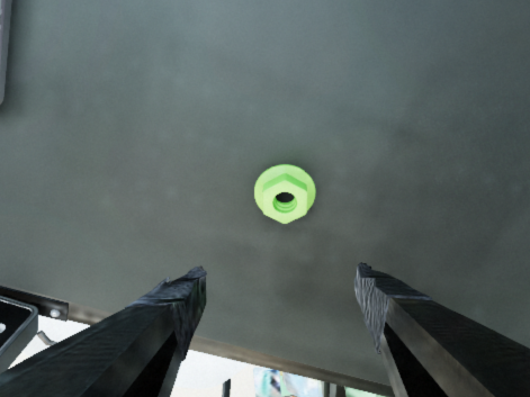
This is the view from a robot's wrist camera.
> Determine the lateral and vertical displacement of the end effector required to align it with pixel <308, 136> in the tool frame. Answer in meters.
The in-plane displacement from the gripper axis to pixel <308, 136> amounts to 0.015 meters to the right and 0.037 meters up.
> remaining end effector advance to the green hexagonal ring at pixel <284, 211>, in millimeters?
Looks like 53 millimeters.
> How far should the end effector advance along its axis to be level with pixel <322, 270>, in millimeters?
About 65 millimeters, forward only.
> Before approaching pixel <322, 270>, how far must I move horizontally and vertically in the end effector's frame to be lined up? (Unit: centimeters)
Move the gripper 2.8 centimeters to the right and 5.5 centimeters down.
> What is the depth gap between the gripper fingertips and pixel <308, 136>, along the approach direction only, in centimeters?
Still 6.4 centimeters.
